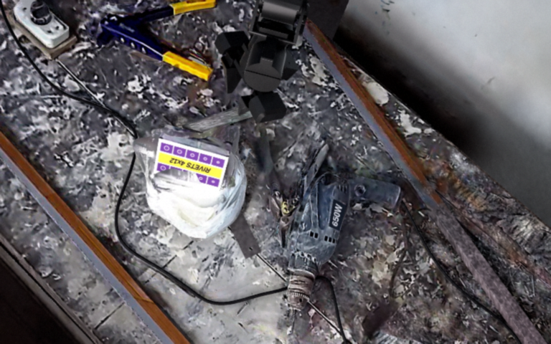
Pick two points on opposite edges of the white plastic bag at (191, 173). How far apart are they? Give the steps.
Real size ~ 18.9 cm
Opposite edges: (185, 131), (202, 241)
Size in the image = sqrt((202 - 185)**2 + (241 - 131)**2) = 111 px
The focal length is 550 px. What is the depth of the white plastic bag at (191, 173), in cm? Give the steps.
Depth = focal length * real size / size in the image = 550 * 18.9 / 111 = 93.6 cm
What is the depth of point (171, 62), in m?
1.102
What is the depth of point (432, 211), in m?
1.057
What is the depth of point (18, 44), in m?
1.010
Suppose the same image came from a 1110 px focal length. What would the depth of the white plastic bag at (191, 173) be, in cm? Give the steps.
Depth = focal length * real size / size in the image = 1110 * 18.9 / 111 = 189.0 cm
